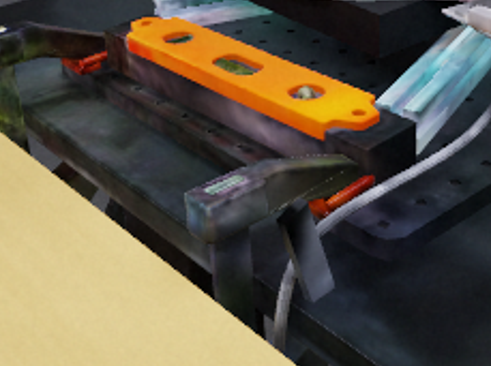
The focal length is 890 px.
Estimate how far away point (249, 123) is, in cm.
47.5
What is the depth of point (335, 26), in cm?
52.4
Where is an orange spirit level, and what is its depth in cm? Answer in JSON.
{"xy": [196, 71], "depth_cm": 49.6}
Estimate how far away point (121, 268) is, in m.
0.382
